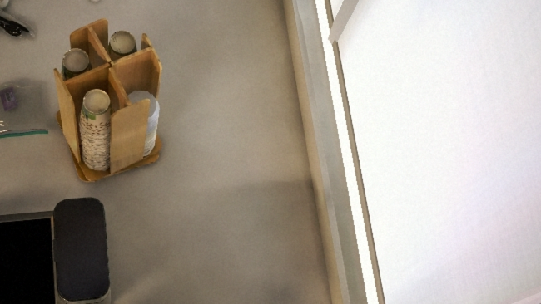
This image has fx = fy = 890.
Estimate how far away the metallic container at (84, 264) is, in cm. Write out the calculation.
Real size ≈ 12.5 cm
Opposite edges: (53, 253), (108, 249)
Size in pixels = √((108 - 53)² + (253 - 249)²) = 55 px
Depth = focal length · real size / size in pixels = 890 · 12.5 / 55 = 202.3 cm
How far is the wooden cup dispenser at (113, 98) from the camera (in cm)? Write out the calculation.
Real size ≈ 24.1 cm
Opposite edges: (58, 102), (158, 96)
Size in pixels = √((158 - 58)² + (102 - 96)²) = 100 px
Depth = focal length · real size / size in pixels = 890 · 24.1 / 100 = 214.5 cm
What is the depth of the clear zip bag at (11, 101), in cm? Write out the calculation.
Real size ≈ 15.0 cm
Opposite edges: (9, 83), (15, 136)
Size in pixels = √((15 - 9)² + (136 - 83)²) = 53 px
Depth = focal length · real size / size in pixels = 890 · 15.0 / 53 = 251.9 cm
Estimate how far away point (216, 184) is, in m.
2.391
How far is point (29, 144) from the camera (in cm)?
236.8
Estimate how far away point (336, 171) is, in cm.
234.0
